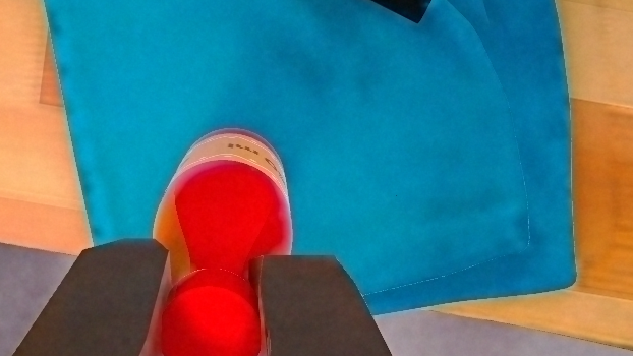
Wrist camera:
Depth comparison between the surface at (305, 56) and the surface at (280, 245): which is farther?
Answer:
the surface at (305, 56)
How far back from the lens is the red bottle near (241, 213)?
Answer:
141 millimetres
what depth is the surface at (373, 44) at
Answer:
212 millimetres
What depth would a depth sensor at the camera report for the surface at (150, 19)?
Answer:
203 millimetres
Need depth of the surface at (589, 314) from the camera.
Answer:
251 millimetres
